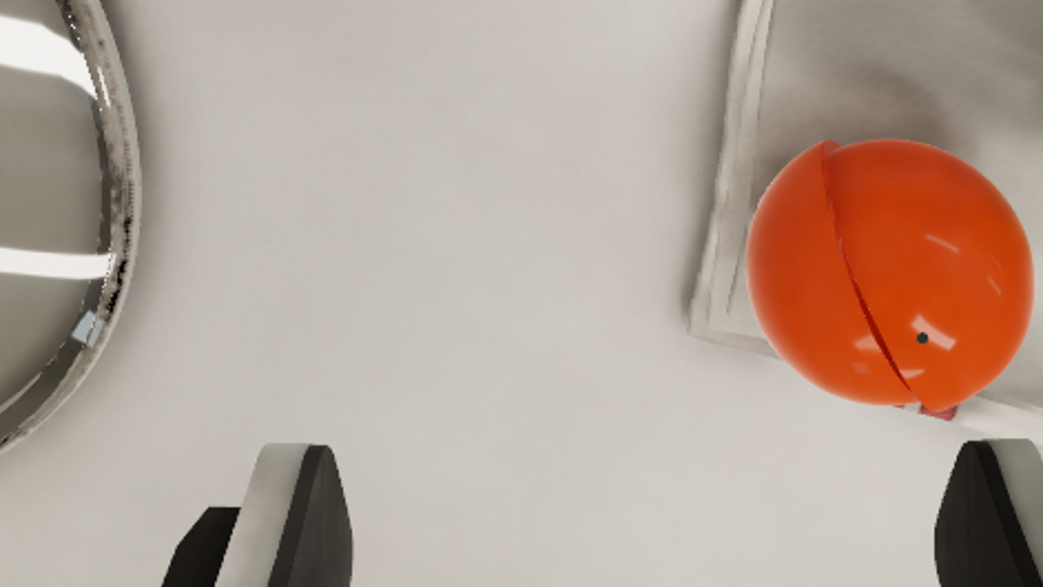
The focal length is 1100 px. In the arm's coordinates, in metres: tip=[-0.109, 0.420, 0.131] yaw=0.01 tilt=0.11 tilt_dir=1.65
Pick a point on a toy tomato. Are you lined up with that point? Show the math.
Toy tomato: pixel (844, 328)
Where the gripper would land: (624, 42)
Offset right in the picture ≈ 0.043 m
Offset up in the picture ≈ -0.037 m
Picture right, in the arm's axes = (cos(yaw), sin(yaw)) = (cos(0.01), sin(0.01)) = (1.000, 0.010)
Picture up, in the arm's axes = (-sin(yaw), cos(yaw)) = (-0.010, 1.000)
Move = offset right × picture right + offset up × picture up = 0.043 × (1.000, 0.010) + (-0.037) × (-0.010, 1.000) = (0.043, -0.037) m
Goal = tip + move = (-0.109, 0.420) + (0.043, -0.037) = (-0.066, 0.383) m
Length of the move = √(0.043² + (-0.037)²) = 0.057 m
Lined up (within 0.02 m)? 0.057 ≥ 0.02, so no
